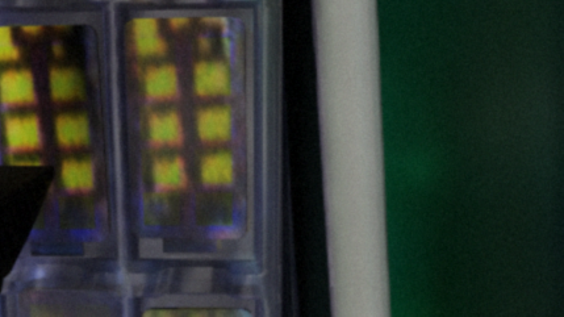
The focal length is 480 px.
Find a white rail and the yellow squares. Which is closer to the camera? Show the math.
White rail: at (351, 268), depth ~ 32.5 cm
Yellow squares: at (186, 157), depth ~ 20.7 cm
Compare the depths: 20.7 < 32.5
Closer to the camera: yellow squares
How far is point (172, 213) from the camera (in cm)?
21.1
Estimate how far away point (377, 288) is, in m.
0.325
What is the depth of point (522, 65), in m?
0.304
